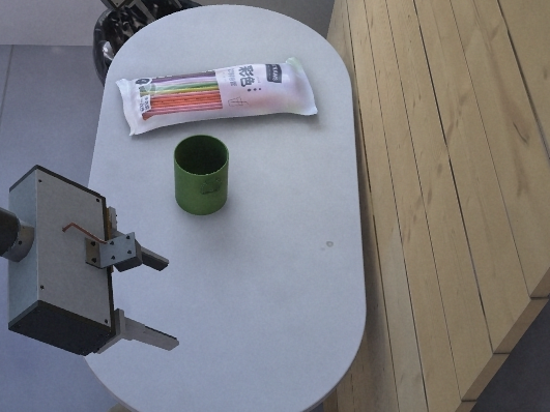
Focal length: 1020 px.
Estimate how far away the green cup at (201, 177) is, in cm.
144.8
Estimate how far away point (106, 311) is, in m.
0.887
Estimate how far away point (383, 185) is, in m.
1.416
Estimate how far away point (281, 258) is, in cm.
141.6
